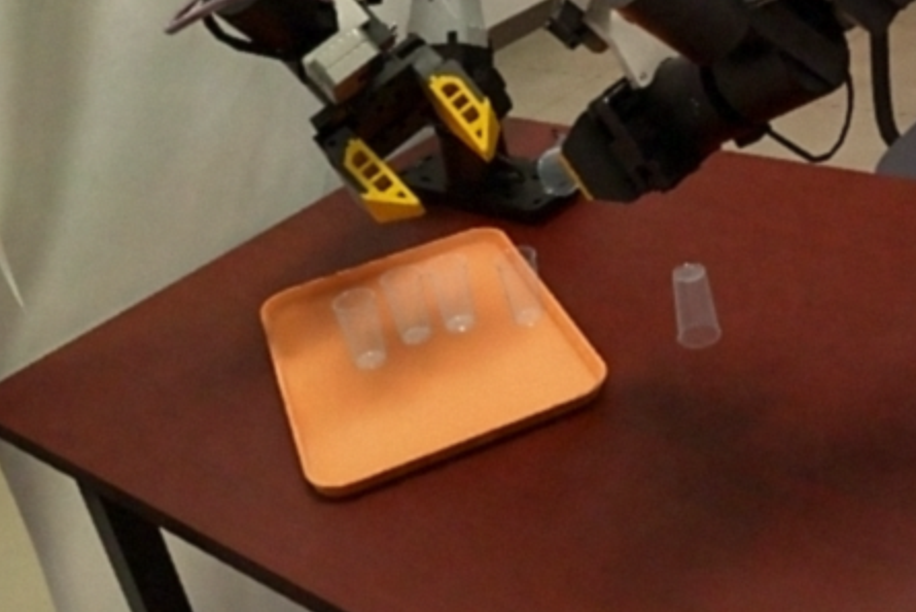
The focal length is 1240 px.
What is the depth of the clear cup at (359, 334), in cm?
92.6
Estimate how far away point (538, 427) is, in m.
0.840
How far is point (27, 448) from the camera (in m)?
0.937
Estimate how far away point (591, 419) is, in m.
0.839
